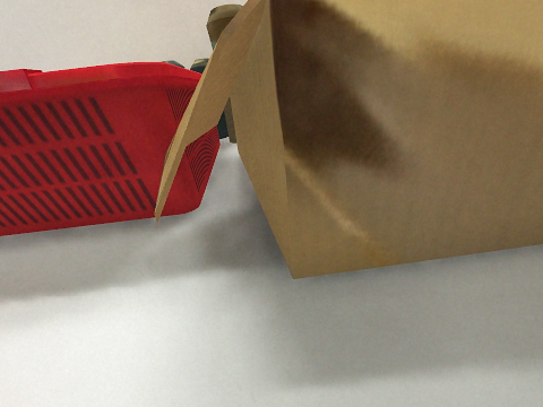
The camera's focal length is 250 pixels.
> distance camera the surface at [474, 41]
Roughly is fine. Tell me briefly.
In this image, the depth of the surface at [474, 41] is roughly 8 cm.
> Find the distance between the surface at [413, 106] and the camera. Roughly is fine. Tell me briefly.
The surface at [413, 106] has a depth from the camera of 8 cm.
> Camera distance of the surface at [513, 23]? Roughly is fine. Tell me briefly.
The z-distance from the camera to the surface at [513, 23] is 8 cm.
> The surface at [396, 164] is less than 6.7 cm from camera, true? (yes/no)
No.
